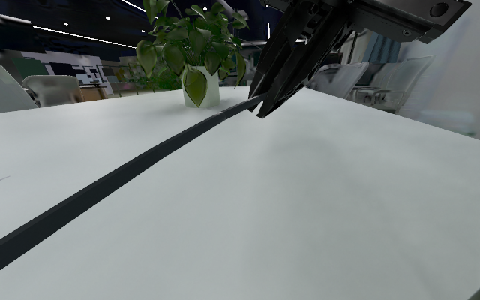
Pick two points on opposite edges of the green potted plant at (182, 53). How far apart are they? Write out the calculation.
True size ≈ 29.6 cm
Edge pixels: (136, 51), (242, 56)
Size in the image = √((242 − 136)² + (56 − 51)²) = 106 px
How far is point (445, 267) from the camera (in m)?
0.075
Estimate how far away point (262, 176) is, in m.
0.147
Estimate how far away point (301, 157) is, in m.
0.179
